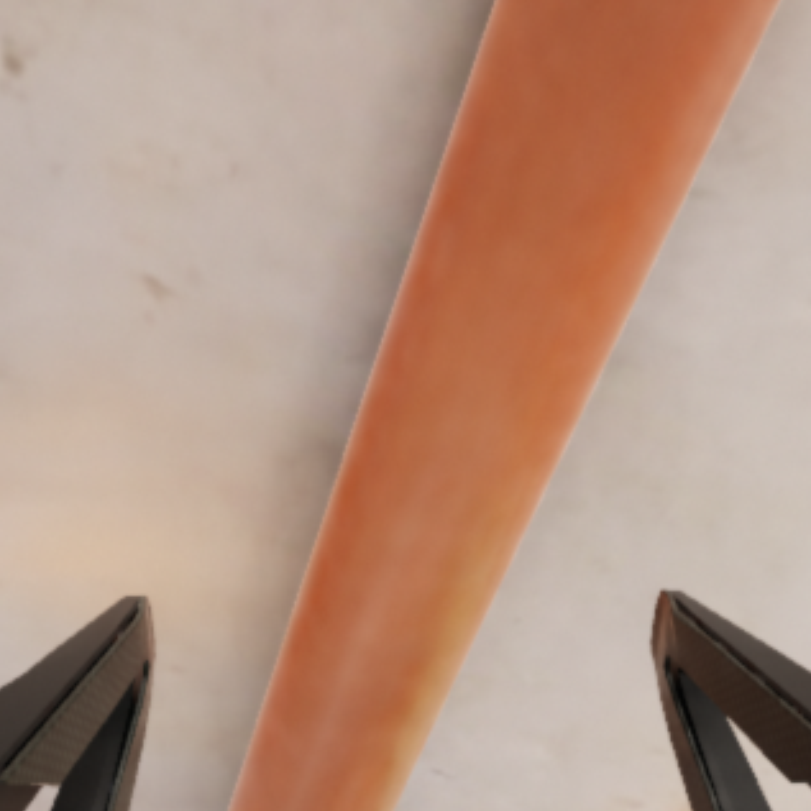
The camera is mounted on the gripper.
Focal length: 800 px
Forward gap along the gripper's axis between gripper tips and the point at (269, 779), in cm? Round it. Tell me briefly.
About 7 centimetres, forward only.

Seen from my wrist camera, is the point at (269, 779) above or below my line, and how far, in cm? Round it. Answer in a sentence.
Nudge it 13 centimetres down.

Figure out whether the point at (269, 779) lies left or right of the hand. Tell me briefly.
Left, that's it.

